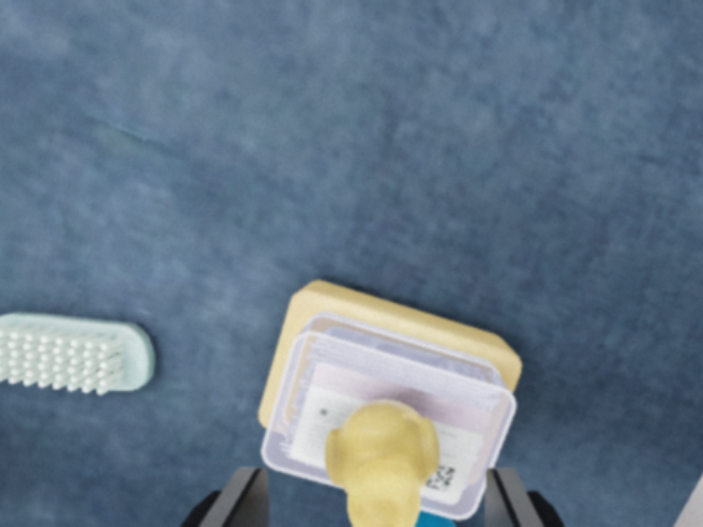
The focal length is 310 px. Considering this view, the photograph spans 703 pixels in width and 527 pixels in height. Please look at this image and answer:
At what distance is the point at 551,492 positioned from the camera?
167 mm

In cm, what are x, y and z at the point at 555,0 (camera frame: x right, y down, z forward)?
(9.9, -12.6, 13.7)

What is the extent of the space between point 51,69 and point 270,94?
4.17 inches

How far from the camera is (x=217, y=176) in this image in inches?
6.74

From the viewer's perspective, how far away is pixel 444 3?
0.477ft

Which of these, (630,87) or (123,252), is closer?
(630,87)

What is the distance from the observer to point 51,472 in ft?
0.676

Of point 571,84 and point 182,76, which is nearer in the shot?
point 571,84

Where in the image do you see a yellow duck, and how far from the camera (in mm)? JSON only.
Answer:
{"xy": [377, 445], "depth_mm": 95}

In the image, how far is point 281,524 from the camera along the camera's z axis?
192 millimetres

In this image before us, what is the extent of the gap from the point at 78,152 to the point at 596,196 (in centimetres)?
26.4

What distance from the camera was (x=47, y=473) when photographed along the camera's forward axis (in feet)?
0.677

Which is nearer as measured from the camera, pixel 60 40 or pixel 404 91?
pixel 404 91

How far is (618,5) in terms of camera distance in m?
0.133

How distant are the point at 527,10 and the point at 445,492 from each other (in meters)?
0.218

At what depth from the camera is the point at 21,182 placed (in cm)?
18.6

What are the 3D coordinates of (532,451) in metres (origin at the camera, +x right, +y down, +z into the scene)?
(0.105, 0.108, 0.165)

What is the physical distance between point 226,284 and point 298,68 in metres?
0.116

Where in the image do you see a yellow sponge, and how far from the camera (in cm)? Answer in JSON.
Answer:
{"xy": [457, 334], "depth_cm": 13.8}
